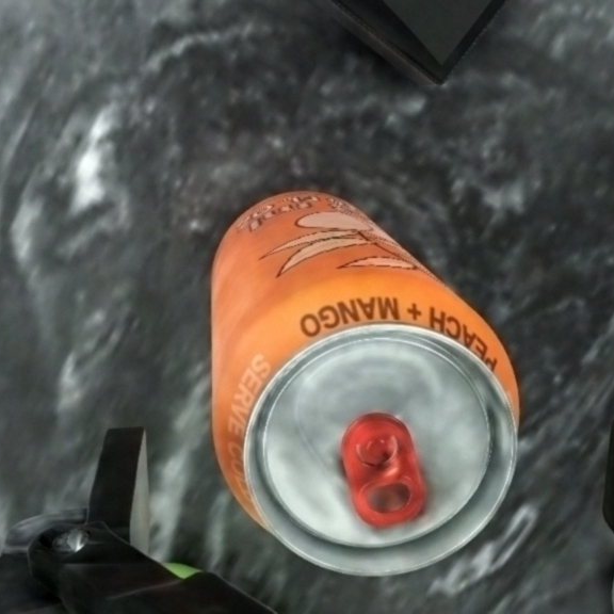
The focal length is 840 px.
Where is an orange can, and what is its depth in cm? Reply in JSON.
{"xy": [307, 335], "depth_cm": 16.5}
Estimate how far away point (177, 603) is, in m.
0.089
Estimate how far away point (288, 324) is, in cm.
16.9
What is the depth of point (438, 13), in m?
0.264
